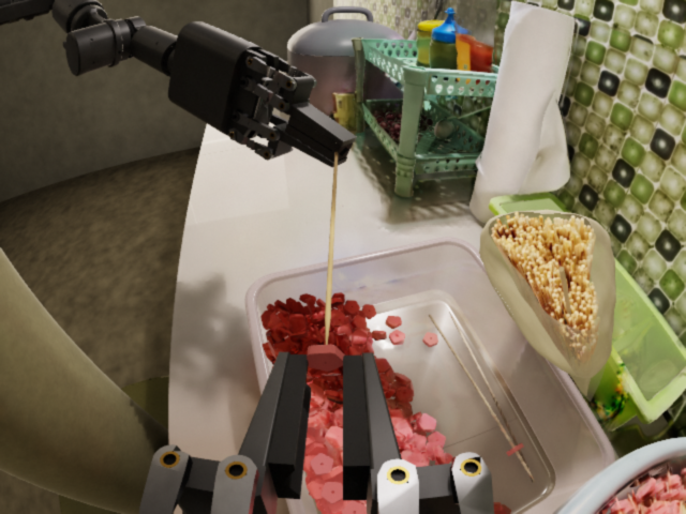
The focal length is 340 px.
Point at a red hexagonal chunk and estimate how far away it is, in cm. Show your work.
Pixel: (333, 358)
Opposite edges: (306, 358), (342, 358)
Span in the image = 342 - 306 = 36 px
Actual span ≈ 1.4 cm
Distance from the camera = focal length · actual span / span in the image = 340 · 1.4 / 36 = 13.2 cm
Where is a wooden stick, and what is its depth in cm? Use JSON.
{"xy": [330, 290], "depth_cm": 16.0}
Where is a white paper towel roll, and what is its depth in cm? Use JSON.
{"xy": [504, 165], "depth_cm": 40.8}
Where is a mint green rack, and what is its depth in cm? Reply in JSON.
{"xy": [414, 76], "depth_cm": 38.2}
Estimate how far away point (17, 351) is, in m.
0.150
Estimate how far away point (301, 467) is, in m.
0.101
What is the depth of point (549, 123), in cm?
34.1
